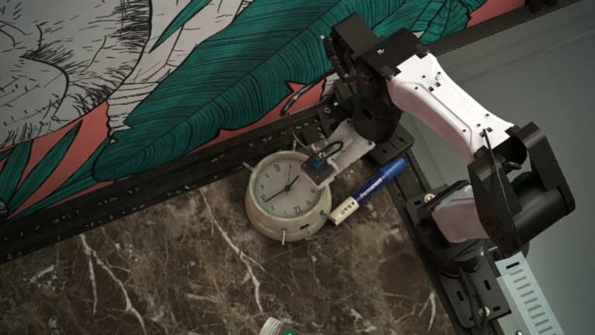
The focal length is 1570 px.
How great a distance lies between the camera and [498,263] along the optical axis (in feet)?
6.97

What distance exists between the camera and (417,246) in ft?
7.00

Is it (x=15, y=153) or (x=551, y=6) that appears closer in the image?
(x=15, y=153)

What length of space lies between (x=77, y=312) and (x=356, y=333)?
1.231ft

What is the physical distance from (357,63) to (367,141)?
141 mm

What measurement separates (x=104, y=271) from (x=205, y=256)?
0.456ft

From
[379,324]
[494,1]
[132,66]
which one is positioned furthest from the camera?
[494,1]

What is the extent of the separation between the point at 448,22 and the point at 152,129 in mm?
452

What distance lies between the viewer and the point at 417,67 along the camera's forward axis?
1829mm

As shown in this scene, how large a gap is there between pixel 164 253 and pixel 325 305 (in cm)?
23.2

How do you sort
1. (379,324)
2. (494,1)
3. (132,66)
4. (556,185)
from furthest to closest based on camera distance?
(494,1), (379,324), (132,66), (556,185)

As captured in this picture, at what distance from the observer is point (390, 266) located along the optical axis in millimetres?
2125

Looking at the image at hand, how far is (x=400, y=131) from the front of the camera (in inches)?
79.57

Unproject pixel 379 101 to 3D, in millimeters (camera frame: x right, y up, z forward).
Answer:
(101, 81, 1930)

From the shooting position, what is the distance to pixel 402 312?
2.10 meters

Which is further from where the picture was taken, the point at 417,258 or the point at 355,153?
the point at 417,258

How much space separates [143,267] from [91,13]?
446 mm

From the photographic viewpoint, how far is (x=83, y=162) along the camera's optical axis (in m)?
2.14

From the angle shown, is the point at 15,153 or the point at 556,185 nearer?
the point at 556,185

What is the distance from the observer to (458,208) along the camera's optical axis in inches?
75.11

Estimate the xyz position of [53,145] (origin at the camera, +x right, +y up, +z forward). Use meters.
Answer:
(-0.321, 0.029, 2.064)

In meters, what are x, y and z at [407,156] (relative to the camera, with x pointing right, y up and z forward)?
(0.154, 0.016, 2.200)

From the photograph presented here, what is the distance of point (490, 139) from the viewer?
1.74 m
